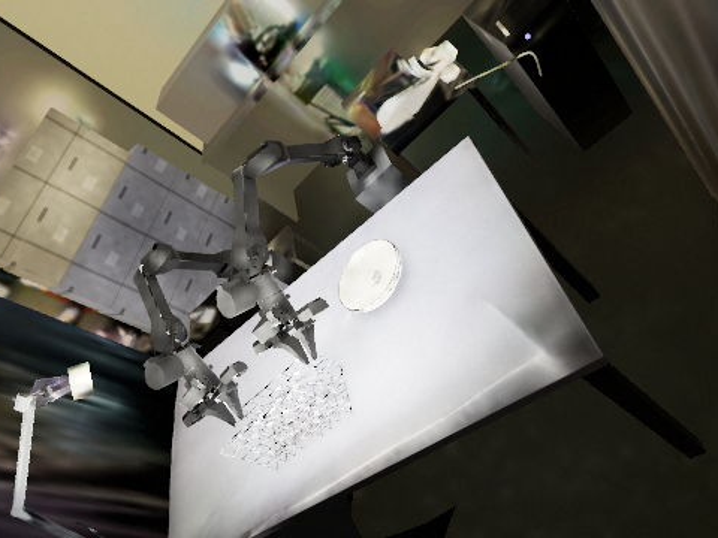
Prompt: Please determine whether the cream plate seen at (355, 287) is closer to the camera than the point at (323, 471).
Response: No

Prompt: I want to know how far the point at (418, 307) is from the camera.
Response: About 0.973 m

Prompt: the depth at the point at (168, 366)?
Response: About 0.992 m

Prompt: For this image, is the point at (368, 172) less than 0.6 m away from the camera?
Response: No

